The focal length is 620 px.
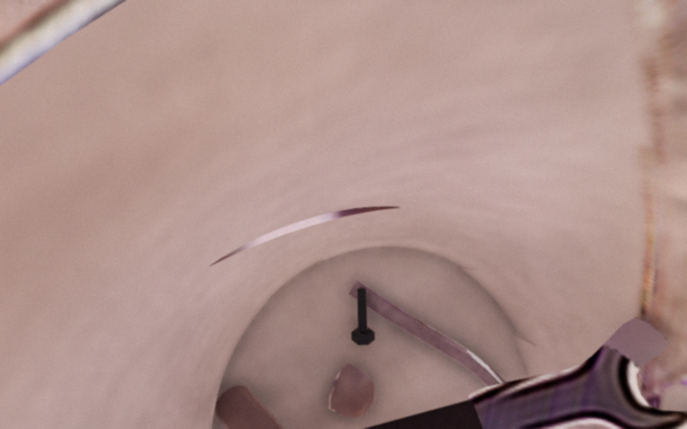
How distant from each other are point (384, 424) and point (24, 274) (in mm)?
240

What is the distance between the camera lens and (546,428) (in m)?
0.281

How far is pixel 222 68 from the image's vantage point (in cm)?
11.5

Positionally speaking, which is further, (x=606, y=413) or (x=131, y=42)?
(x=606, y=413)

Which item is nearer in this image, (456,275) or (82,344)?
(82,344)

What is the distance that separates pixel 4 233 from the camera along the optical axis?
112 mm

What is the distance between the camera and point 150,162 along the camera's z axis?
13.3 centimetres

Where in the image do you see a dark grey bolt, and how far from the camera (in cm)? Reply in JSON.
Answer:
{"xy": [364, 338], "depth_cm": 38.8}

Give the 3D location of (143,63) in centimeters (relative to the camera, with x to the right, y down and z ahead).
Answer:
(-3.2, -2.4, 9.9)

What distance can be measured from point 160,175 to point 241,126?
0.022 m

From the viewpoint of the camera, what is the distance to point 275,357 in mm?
419

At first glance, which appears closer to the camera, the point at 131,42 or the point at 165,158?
the point at 131,42

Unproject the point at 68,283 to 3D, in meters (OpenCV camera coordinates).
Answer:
(-0.067, 0.017, 0.151)

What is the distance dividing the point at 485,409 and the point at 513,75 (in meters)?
0.191

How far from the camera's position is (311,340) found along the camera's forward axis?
0.421 meters

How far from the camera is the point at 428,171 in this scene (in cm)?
23.7

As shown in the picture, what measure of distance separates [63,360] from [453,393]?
0.951 ft

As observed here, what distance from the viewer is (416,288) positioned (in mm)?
425
